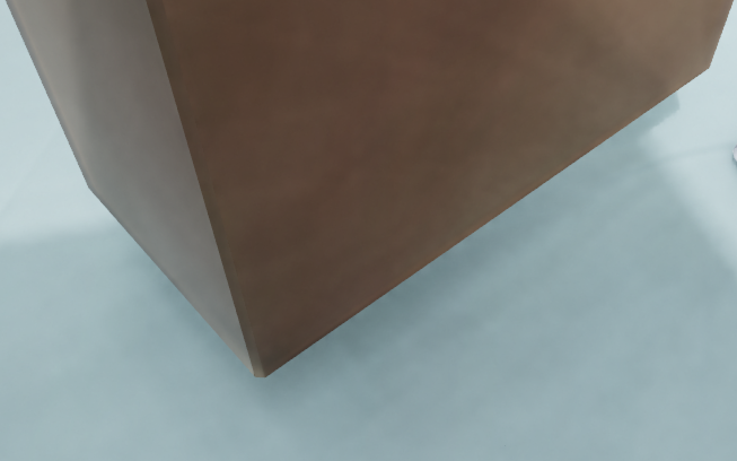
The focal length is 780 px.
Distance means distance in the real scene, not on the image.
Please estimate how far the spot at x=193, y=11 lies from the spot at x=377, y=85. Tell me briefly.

~5.7 cm

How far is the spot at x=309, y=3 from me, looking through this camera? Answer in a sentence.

It's about 15.2 cm away.

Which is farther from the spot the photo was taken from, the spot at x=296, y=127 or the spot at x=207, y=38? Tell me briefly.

the spot at x=296, y=127

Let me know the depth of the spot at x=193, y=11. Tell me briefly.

13.5 cm.

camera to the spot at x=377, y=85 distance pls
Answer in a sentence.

The camera is 18.1 cm from the spot at x=377, y=85.

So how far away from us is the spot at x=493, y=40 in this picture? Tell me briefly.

Somewhere near 20.1 cm.

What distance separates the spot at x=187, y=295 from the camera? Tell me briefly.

Around 24.3 cm.

